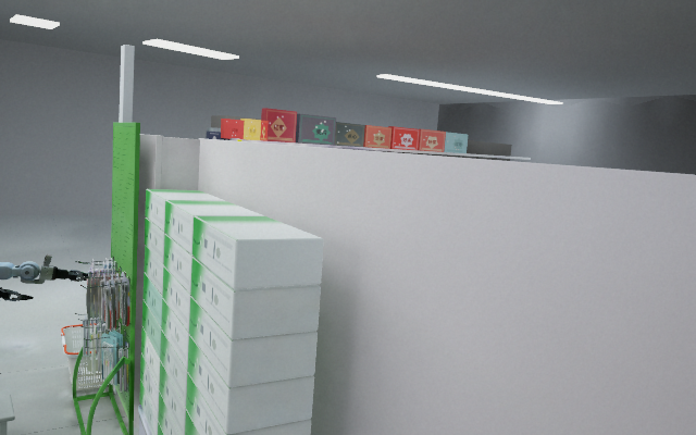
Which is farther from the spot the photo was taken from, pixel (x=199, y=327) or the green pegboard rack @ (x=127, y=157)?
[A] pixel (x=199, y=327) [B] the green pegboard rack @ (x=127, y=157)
B
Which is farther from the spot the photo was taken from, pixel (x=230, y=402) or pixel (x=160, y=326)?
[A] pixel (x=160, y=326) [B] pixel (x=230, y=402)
A
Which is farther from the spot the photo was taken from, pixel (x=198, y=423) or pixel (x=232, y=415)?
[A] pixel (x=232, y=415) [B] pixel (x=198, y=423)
B
